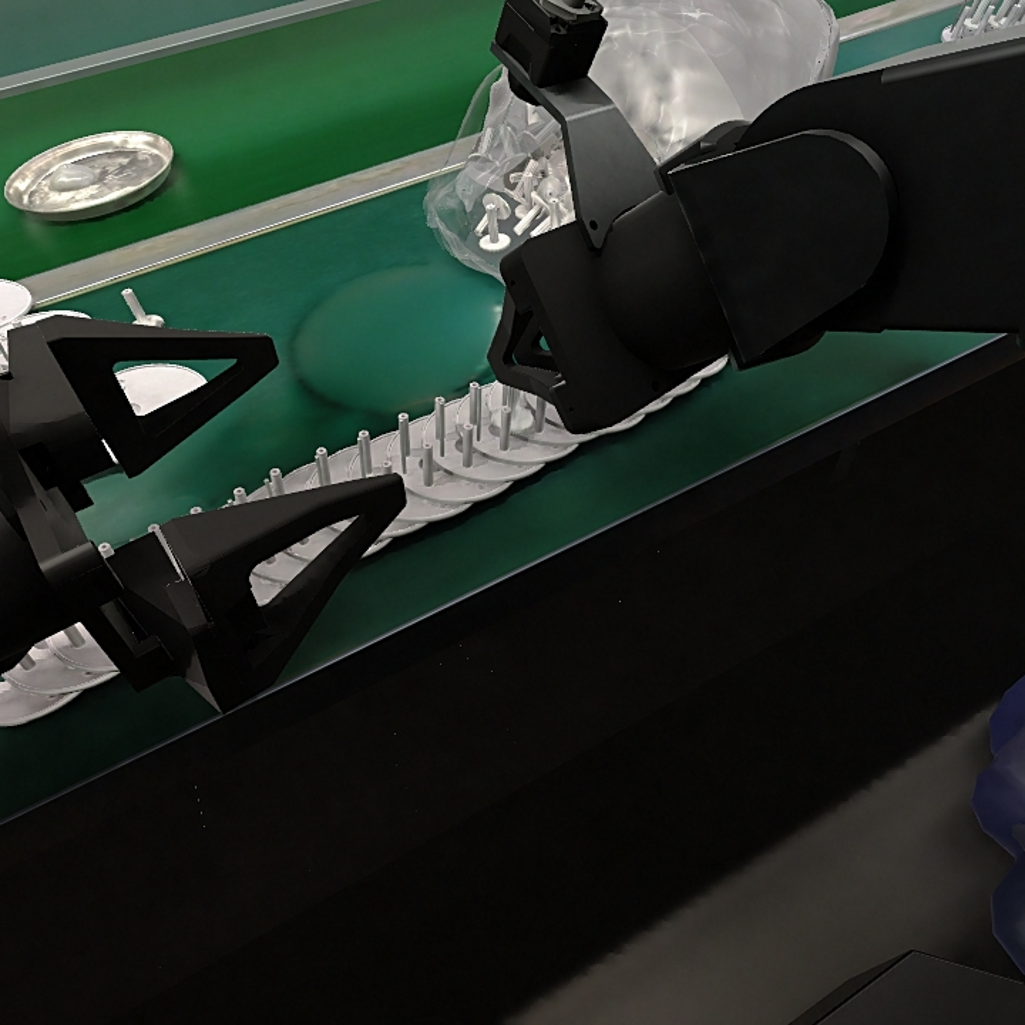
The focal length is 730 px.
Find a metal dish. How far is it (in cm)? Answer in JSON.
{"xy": [101, 161], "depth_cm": 62.1}
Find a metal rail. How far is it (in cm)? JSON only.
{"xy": [355, 190], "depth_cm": 54.6}
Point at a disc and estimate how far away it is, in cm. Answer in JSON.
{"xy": [493, 449], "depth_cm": 35.2}
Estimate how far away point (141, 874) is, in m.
0.966
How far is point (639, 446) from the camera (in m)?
0.361
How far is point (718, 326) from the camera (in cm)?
21.9
